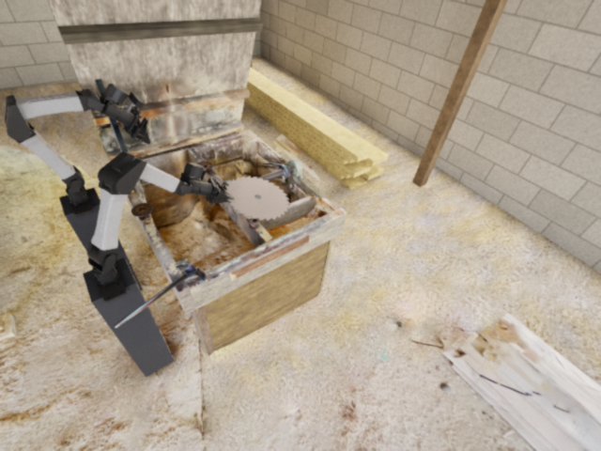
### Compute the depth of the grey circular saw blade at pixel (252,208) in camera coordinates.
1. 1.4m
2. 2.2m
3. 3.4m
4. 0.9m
1

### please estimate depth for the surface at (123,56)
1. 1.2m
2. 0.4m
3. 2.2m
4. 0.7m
1

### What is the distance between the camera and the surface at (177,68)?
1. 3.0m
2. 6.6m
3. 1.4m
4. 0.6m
3

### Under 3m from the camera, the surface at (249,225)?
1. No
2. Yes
2

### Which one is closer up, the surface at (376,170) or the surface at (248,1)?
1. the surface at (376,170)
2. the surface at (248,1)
2

